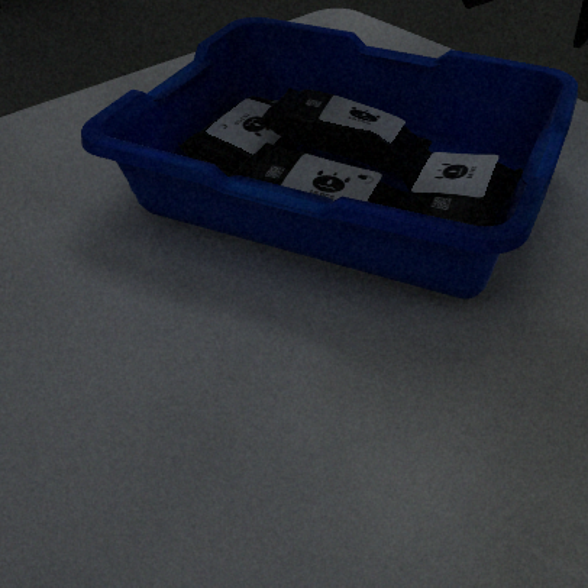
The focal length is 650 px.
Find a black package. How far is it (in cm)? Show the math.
Pixel: (332, 128)
Edge pixels: (272, 104), (419, 154)
Apparent size = sqrt((419 - 272)^2 + (154 - 104)^2) = 155 px
Real size: about 12.9 cm
Distance = focal length * real size / apparent size = 650 * 12.9 / 155 = 54.1 cm
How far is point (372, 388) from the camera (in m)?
0.388
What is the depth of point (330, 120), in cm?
52.0
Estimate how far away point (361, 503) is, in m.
0.334
